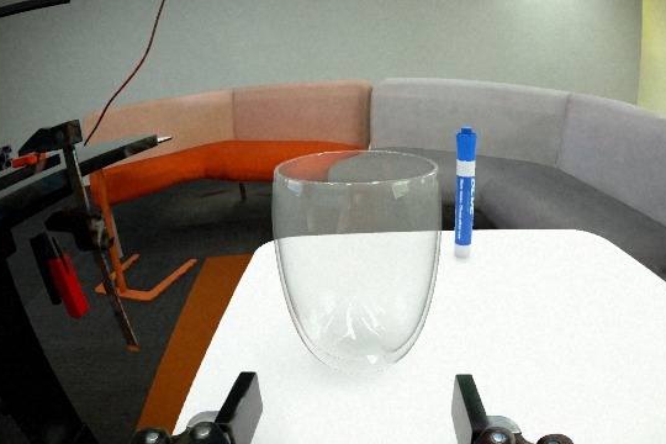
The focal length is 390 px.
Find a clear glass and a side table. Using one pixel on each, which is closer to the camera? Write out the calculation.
Clear glass: pixel (365, 247), depth ≈ 16.3 cm
Side table: pixel (173, 278), depth ≈ 163.0 cm
Compare the depths: 16.3 < 163.0
Closer: clear glass
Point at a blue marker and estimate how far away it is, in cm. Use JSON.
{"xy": [464, 236], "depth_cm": 34.9}
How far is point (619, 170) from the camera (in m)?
1.332
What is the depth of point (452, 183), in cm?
148.5
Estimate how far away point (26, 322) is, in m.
0.294
